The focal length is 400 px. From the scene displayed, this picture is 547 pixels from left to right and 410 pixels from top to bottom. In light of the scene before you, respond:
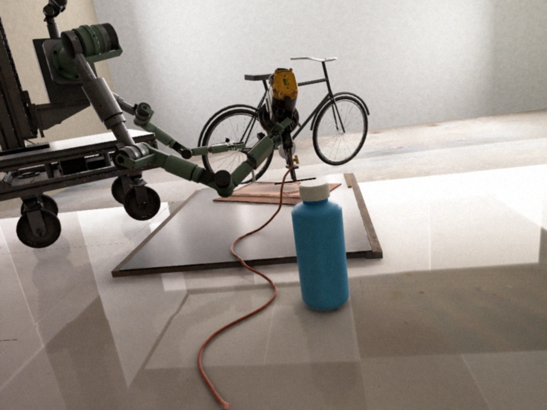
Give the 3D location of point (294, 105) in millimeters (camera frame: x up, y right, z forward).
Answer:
(360, 77, 1464)

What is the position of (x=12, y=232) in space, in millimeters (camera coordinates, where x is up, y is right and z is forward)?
(-129, -1226, 1894)

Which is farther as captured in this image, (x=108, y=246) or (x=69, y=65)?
(x=108, y=246)

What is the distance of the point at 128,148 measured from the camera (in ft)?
4.177

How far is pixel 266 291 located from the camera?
3.395 ft

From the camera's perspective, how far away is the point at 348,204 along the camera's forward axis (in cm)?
154.3

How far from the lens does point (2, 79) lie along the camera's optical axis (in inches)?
59.12

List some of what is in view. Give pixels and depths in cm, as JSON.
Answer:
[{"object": "cord", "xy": [223, 403], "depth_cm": 65.0}, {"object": "blue water flask", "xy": [326, 237], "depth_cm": 85.5}]

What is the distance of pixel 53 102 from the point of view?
4.961 ft

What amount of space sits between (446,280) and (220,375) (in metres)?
0.579

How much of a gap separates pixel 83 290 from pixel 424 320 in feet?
3.086

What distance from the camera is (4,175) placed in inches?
66.60

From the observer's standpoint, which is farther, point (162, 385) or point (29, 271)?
point (29, 271)

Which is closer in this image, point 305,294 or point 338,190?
point 305,294

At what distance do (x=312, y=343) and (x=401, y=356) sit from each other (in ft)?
0.560

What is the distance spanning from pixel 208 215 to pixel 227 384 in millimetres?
984

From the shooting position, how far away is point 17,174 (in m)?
1.813

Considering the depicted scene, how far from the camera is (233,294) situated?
3.427 feet
